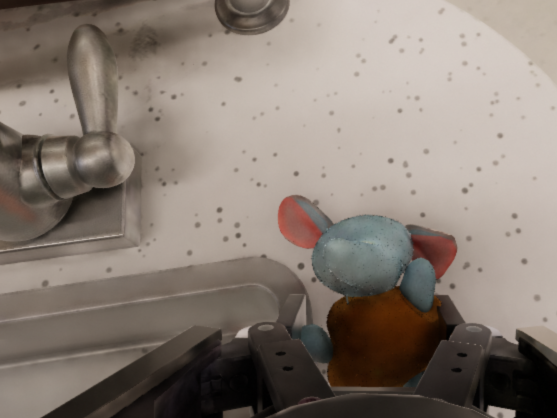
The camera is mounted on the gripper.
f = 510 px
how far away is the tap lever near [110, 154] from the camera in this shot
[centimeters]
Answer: 22.9
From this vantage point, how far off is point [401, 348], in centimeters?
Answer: 16.7
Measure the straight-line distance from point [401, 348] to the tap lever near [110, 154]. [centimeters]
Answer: 14.5
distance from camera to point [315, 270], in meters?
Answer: 0.196
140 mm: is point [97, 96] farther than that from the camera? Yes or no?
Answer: yes
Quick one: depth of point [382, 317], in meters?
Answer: 0.169
